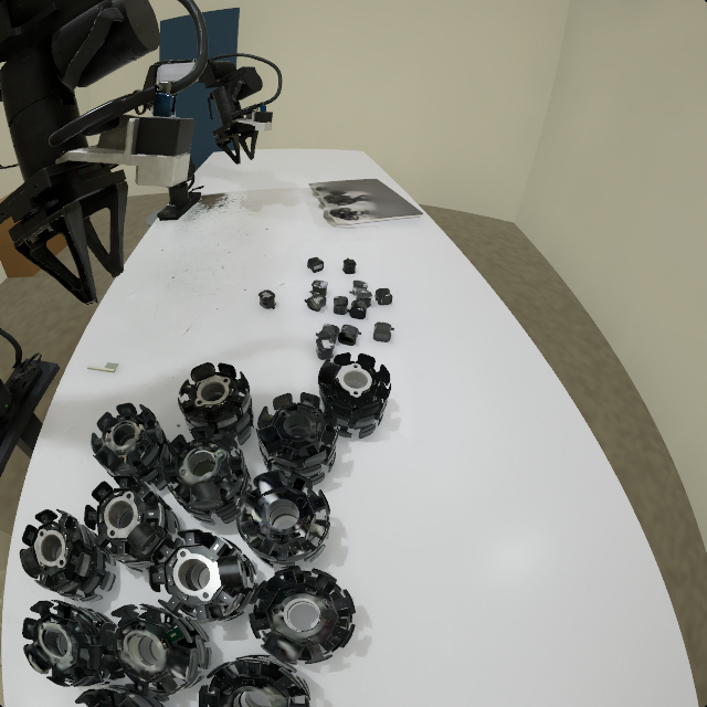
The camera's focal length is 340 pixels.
Prompt: Give an estimate of the distance between the spot at (234,601) and the black eight pole stator @ (140,533). Use cm.
Response: approx. 10.2 centimeters

Prompt: Tell me the distance from the camera to the spot at (99,65). Use cm.
Response: approx. 11.9 centimeters

Prompt: How far is the black eight pole stator @ (140,533) from me, looking through this camera (cm)?
Response: approx. 23.2 centimeters

Prompt: Given the spot at (197,449) and the spot at (234,601), return the one closer to the camera.
Response: the spot at (234,601)

Prompt: Please give distance of the spot at (263,424) from the spot at (99,65). Use cm.
Response: approx. 36.0 centimeters

Prompt: From the camera's point of view, is the spot at (365,206) or the spot at (263,424) farther away?
Response: the spot at (365,206)

Prompt: Compare the depth of the spot at (358,391) and the spot at (119,615). Which is farther?
Response: the spot at (358,391)

Prompt: What's the length of the vector from the spot at (119,615) to the spot at (365,206) (cm)?
Response: approx. 103.1 centimeters

